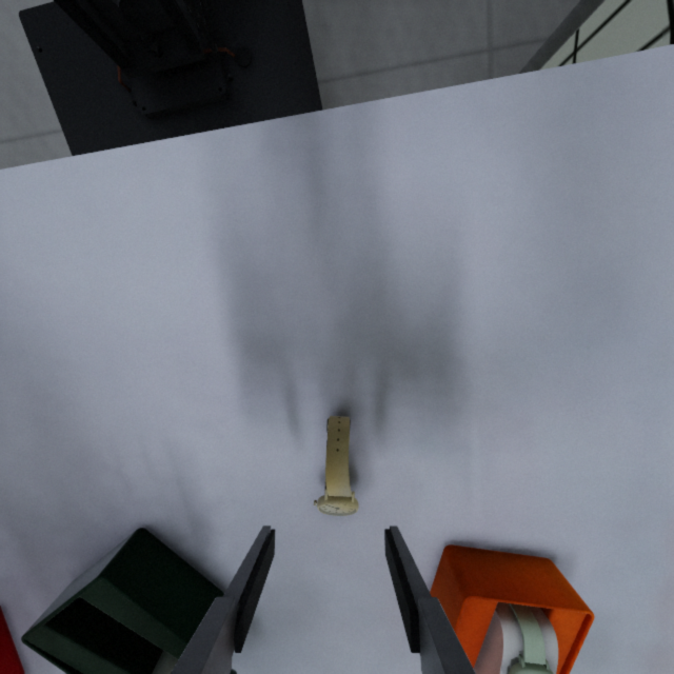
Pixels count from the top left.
| the cream watch seen at (338,432) distance to camera | 16.0 centimetres. |
| camera-to-spot at pixel (234,104) distance | 46.2 centimetres. |
| the spot at pixel (617,310) z distance from camera | 17.4 centimetres. |
| more remote of the spot at pixel (513,223) and the spot at pixel (262,476) | The spot at pixel (262,476). |
| 3D distance between the spot at pixel (617,310) and the cream watch seen at (338,432) | 21.8 centimetres. |
| the spot at pixel (159,314) depth value | 17.7 centimetres. |
